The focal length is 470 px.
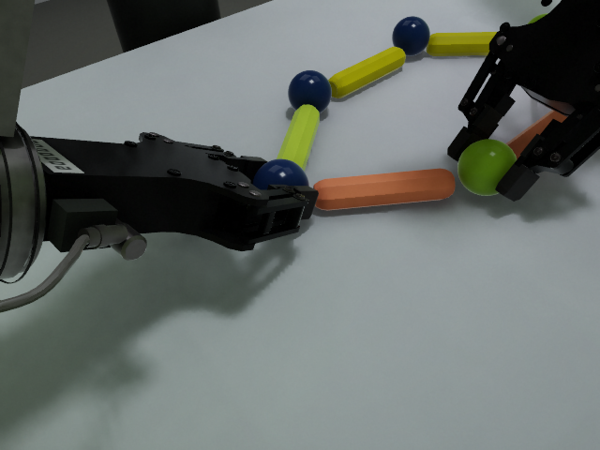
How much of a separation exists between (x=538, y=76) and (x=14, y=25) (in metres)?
0.25

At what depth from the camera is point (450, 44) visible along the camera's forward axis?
42.5 cm

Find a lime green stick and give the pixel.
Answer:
(303, 123)

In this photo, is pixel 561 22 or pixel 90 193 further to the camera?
pixel 561 22

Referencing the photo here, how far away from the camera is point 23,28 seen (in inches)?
5.43

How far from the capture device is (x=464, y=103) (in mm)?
294

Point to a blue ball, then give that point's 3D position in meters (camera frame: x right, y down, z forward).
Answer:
[305,91], at (0.004, -0.098, 0.350)

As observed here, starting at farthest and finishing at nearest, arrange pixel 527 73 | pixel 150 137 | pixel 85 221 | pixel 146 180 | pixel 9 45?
pixel 527 73, pixel 150 137, pixel 146 180, pixel 85 221, pixel 9 45

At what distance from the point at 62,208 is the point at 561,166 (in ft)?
0.78

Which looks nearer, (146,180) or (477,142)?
(146,180)

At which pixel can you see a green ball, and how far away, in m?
[483, 155], 0.273 m

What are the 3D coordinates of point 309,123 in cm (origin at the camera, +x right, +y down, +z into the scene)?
(0.7, -7.2, 33.5)

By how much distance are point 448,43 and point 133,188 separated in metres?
0.35

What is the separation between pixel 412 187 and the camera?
28.1cm

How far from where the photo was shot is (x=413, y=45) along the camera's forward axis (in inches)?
16.63

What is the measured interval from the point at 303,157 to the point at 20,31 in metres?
0.19

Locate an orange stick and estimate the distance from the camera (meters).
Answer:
(412,184), 0.281 meters

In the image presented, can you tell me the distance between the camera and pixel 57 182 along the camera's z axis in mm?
160

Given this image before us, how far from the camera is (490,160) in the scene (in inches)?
10.64

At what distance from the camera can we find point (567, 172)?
25.8cm

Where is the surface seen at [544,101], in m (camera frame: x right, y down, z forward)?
(0.141, -0.071, 0.275)

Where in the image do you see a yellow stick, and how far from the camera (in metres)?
(471, 43), 0.423 metres
